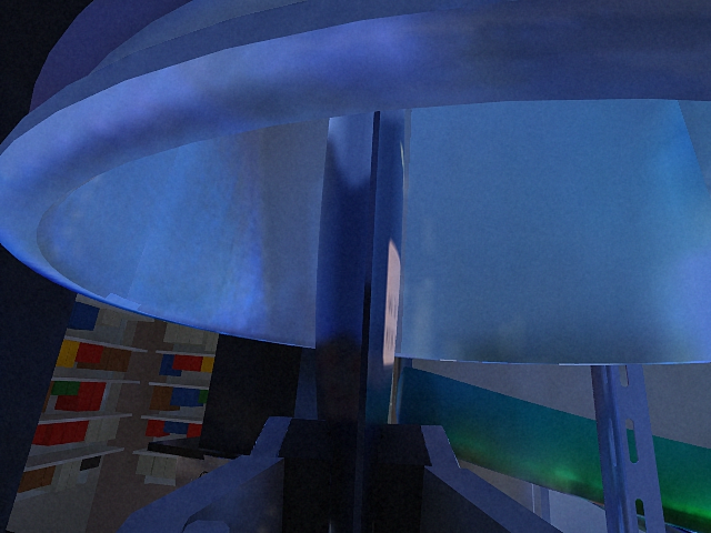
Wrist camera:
Where along the depth axis is the surface at column 19, row 325, counting from the camera?
=> The depth is 21.4 cm.
Checking: how far is the surface at column 244, row 219 from my camera right now?
=> Around 20.2 cm.
What's the camera's distance to the surface at column 446, row 375?
=> 34.2 cm from the camera.
Estimate how far the surface at column 19, row 325 lies from the surface at column 446, row 375 in the physical scene.
=> roughly 30.0 cm
Next, the distance between the surface at column 244, row 219 and the surface at column 57, row 29.
=> My estimate is 17.6 cm.
What depth does the camera see the surface at column 57, row 29 at?
=> Depth: 23.7 cm.
